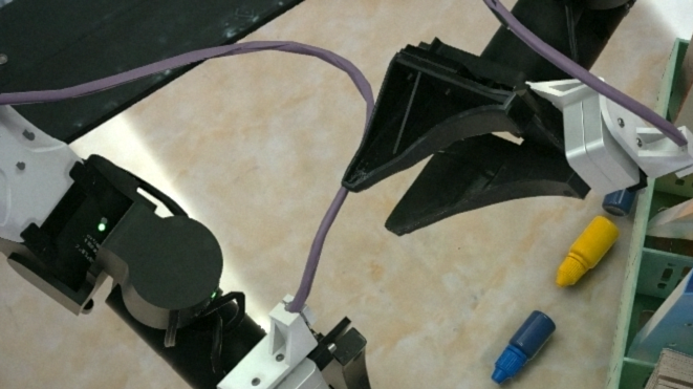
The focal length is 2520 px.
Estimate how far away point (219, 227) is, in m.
1.818
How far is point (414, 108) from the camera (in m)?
1.423
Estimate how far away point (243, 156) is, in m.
1.837
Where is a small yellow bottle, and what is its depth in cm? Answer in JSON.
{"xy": [603, 232], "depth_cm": 180.6}
